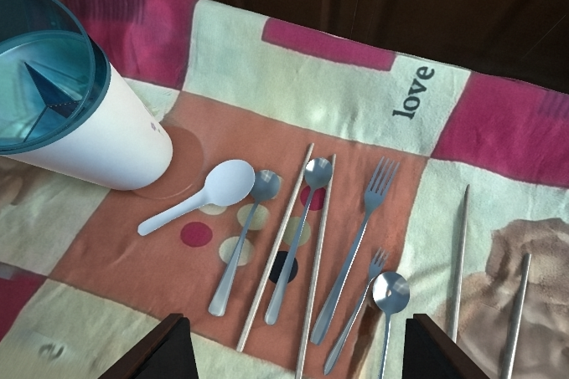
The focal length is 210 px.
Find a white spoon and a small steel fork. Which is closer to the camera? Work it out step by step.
White spoon: pixel (217, 187), depth ≈ 26.4 cm
Small steel fork: pixel (330, 364), depth ≈ 21.1 cm
Comparison: 21.1 < 26.4
Closer to the camera: small steel fork
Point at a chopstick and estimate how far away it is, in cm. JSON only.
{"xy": [458, 282], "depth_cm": 23.0}
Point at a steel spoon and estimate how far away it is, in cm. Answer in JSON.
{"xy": [268, 182], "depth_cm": 26.7}
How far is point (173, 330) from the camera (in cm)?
6.5
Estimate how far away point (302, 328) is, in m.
0.22
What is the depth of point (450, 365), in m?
0.05
